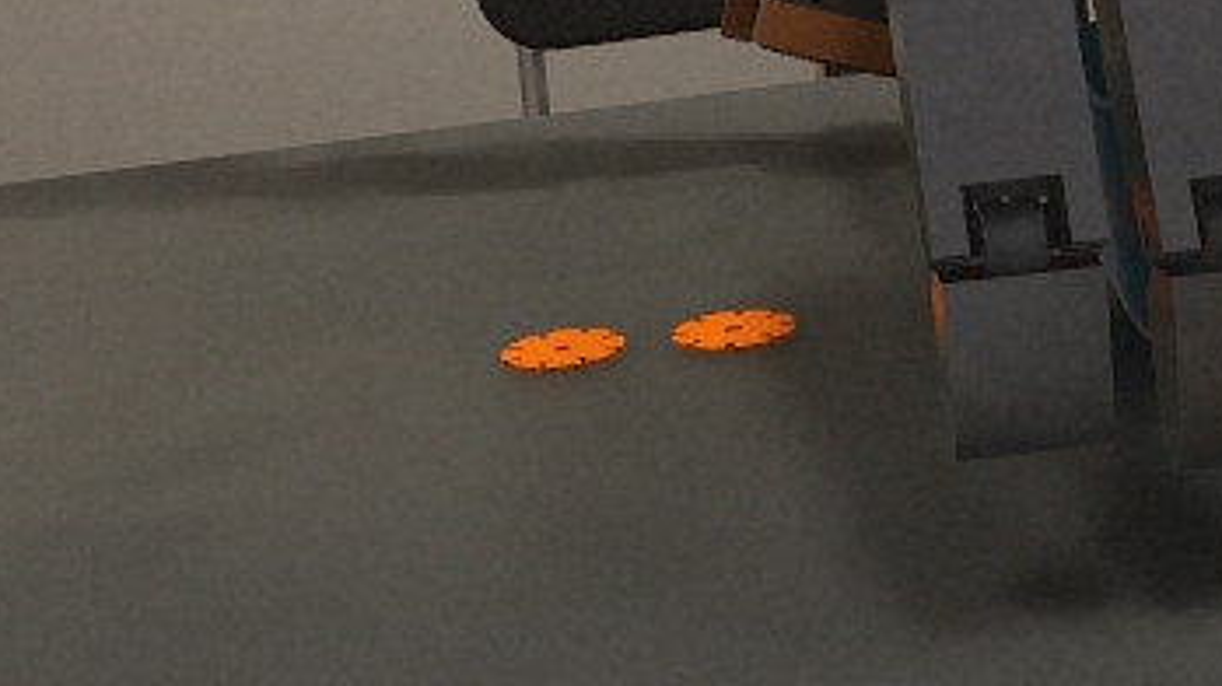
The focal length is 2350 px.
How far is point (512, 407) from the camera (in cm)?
57.1
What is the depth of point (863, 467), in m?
0.502
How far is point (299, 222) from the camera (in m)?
0.804
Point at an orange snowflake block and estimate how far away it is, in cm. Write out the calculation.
Location: (698, 337)
Opposite edges: (675, 332), (793, 332)
Size in pixels = 793 - 675 = 118 px
Actual size: about 3.2 cm
Depth = focal length * actual size / size in pixels = 2350 * 3.2 / 118 = 63.7 cm
